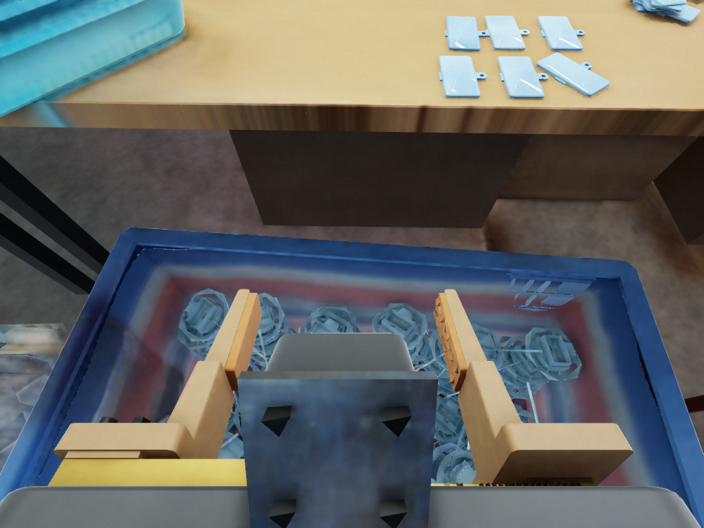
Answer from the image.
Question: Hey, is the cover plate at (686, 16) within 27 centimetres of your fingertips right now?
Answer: No.

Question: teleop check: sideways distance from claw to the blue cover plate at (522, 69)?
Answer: Right: 12.9 centimetres.

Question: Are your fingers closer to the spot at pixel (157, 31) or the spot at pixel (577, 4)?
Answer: The spot at pixel (157, 31).

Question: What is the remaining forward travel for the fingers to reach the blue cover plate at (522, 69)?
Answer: 19.7 centimetres.

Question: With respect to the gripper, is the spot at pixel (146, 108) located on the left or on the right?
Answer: Left.

